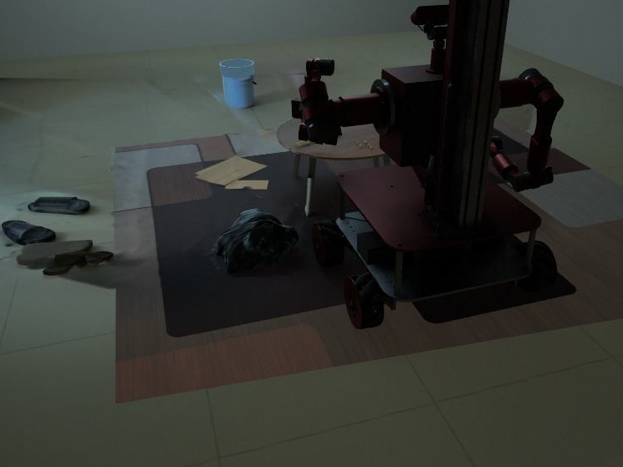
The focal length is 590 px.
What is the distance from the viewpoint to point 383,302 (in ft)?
5.999

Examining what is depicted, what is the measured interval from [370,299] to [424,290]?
6.86 inches

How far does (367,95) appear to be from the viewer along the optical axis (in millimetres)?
1796

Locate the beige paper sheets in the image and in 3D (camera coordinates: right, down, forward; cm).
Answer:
(233, 169), at (-40.3, -33.4, 306.8)

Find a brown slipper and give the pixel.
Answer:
[89, 260]

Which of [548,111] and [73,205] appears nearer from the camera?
[548,111]

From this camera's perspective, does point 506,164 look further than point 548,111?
Yes

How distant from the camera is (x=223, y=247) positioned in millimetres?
2324

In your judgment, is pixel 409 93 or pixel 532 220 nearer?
pixel 409 93

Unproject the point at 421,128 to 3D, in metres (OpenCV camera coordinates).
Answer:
(0.340, -0.327, 1.808)

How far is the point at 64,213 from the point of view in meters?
2.677

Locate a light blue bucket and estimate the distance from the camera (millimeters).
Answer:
(237, 74), 3797 millimeters

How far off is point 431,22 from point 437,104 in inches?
9.49

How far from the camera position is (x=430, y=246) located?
5.677 feet

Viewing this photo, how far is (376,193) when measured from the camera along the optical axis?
204.9cm

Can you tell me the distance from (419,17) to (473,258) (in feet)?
2.669

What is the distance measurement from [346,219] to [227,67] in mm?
1940

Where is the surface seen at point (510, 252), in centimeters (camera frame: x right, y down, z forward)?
(69.4, 6.7, 202.7)

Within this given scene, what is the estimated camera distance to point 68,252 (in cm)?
228.4

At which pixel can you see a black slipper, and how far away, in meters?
(18, 229), 2.455 meters

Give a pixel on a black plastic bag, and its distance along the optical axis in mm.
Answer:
(247, 232), 2242 mm

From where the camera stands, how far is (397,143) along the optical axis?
72.65 inches
